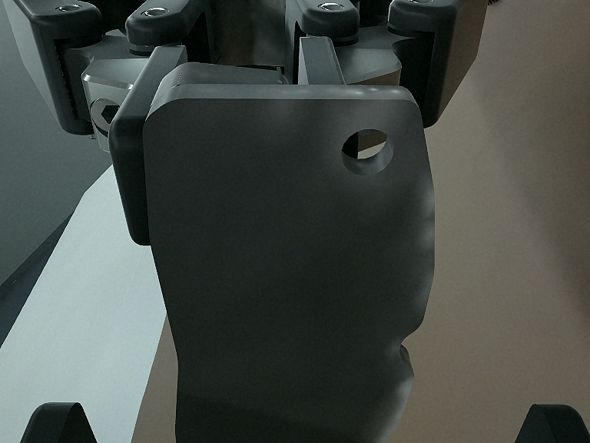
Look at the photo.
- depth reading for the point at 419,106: 12.2 cm
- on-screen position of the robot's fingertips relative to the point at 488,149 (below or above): below
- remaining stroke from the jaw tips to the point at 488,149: 28.2 cm
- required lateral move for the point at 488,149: right
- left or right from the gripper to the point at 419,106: right
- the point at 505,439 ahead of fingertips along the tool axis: 8.2 cm
